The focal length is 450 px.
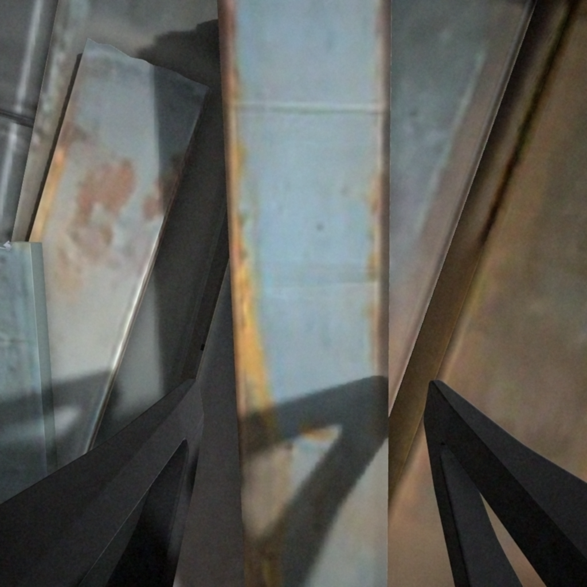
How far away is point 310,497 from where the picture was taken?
0.426ft

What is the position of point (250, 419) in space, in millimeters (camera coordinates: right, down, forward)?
(-12, 35, 127)

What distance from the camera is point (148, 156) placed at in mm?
144

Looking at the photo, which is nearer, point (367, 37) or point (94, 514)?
point (94, 514)

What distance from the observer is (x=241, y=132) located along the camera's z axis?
0.376 ft

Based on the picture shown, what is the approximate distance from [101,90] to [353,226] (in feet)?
0.303

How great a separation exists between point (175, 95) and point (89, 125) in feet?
0.097

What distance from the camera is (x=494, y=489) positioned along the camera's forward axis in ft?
0.243

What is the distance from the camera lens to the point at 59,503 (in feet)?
0.206

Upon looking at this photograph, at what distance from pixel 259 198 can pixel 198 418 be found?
0.192ft

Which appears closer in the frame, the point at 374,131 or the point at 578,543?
the point at 578,543

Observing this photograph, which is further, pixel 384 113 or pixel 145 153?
pixel 145 153

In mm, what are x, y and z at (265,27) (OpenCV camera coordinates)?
(-7, -65, 111)

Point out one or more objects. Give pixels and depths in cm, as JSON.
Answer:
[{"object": "flat bar", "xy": [89, 237], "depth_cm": 14.9}, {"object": "light blue bar", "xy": [293, 147], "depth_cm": 11.5}]

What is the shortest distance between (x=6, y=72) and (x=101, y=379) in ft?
0.436

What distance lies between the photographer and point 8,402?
0.498 ft

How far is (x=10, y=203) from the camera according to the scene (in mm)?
192

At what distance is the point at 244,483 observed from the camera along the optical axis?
130mm
